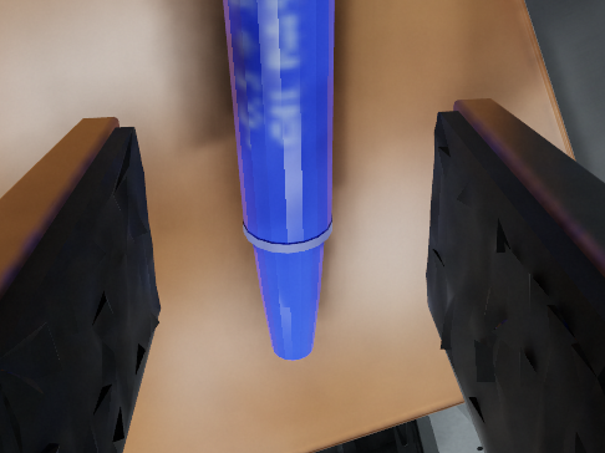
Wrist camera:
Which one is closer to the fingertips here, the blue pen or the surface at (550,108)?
the blue pen

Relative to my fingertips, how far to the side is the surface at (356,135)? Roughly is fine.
right 1 cm

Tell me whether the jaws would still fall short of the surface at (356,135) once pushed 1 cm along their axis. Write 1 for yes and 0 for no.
1

